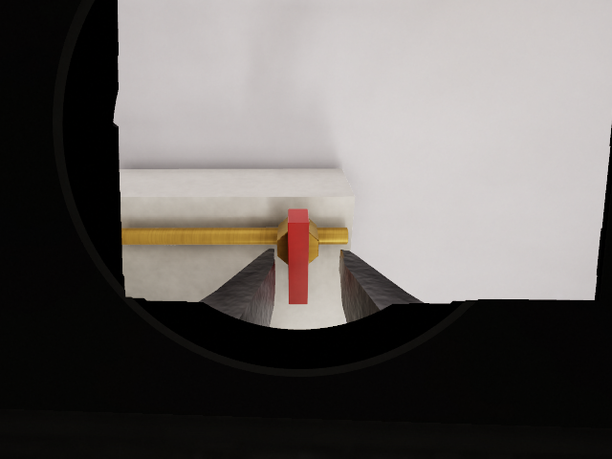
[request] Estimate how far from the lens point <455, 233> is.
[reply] Its depth is about 21cm.
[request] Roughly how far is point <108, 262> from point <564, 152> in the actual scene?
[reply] approx 24cm
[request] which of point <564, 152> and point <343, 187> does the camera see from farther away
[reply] I'd go with point <564, 152>.
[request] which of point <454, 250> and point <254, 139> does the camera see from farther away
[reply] It's point <454, 250>.
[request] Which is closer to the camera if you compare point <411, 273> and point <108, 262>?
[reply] Point <108, 262> is closest.
